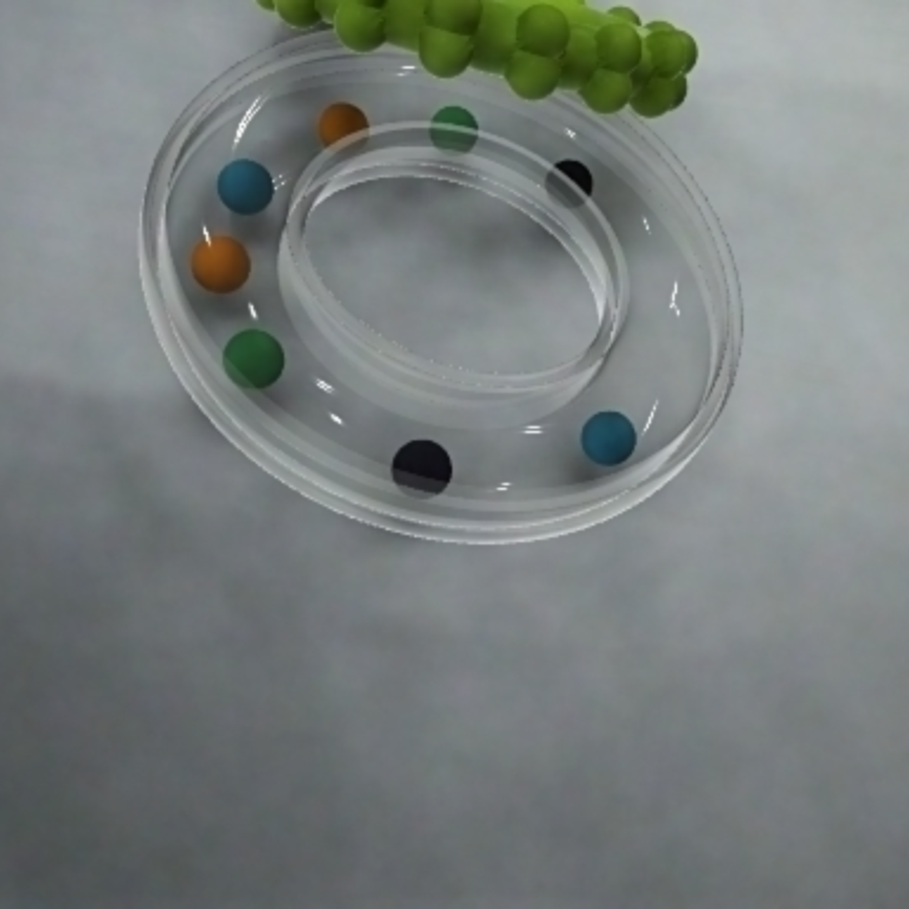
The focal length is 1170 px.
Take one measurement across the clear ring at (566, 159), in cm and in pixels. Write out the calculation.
Physical size ≈ 7.7 cm
Edges: (139, 221), (733, 377)
Size in the image = √((733 − 139)² + (377 − 221)²) = 614 px
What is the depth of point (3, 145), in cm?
16.3
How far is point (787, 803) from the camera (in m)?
0.149
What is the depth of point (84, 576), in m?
0.134
